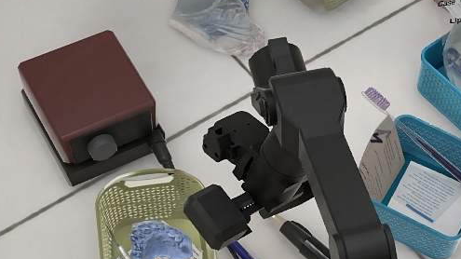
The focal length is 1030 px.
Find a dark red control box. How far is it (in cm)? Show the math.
Location: (76, 113)
Endpoints: (66, 45), (117, 167)
Size in pixels = √((117 − 66)² + (167 − 45)²) = 132 px
Real size ≈ 16.6 cm
Depth = focal length × real size / size in pixels = 1030 × 16.6 / 132 = 129.5 cm
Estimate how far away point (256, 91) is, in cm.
100.6
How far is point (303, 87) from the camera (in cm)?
95.6
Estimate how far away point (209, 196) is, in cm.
106.7
